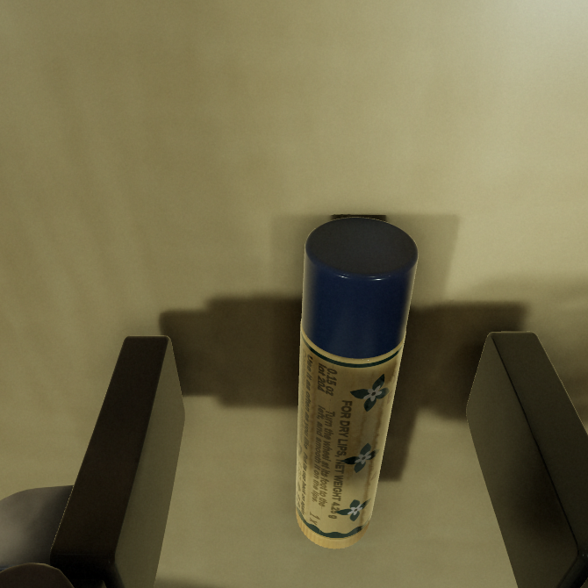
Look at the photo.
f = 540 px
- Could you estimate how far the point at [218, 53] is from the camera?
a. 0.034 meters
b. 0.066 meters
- b
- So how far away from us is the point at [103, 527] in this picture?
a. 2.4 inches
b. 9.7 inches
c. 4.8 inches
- a
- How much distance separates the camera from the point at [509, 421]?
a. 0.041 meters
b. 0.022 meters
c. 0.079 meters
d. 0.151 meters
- c
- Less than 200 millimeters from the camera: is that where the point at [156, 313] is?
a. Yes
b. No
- a
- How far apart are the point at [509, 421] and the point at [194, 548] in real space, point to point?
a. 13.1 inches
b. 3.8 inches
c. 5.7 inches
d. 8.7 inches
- b
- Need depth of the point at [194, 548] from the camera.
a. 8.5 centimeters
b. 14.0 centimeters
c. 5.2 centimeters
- b
